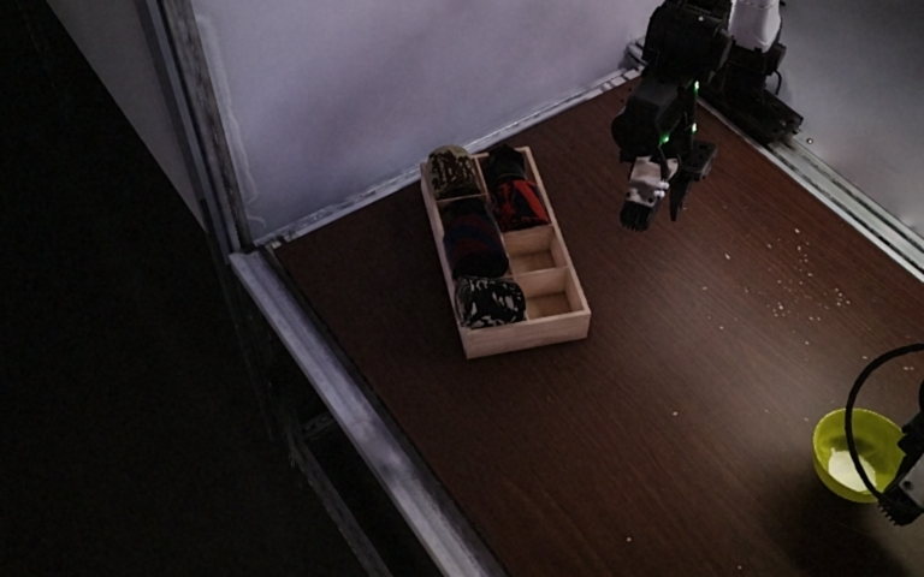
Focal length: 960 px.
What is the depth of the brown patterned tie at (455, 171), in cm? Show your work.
Real size ≈ 6.5 cm
Edges: (428, 178), (473, 167)
Size in pixels = √((473 − 428)² + (178 − 167)²) = 46 px
Distance from the camera = focal length × real size ÷ size in pixels = 960 × 6.5 ÷ 46 = 135.7 cm
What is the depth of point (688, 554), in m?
1.072
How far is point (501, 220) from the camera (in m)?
1.291
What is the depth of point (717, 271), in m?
1.323
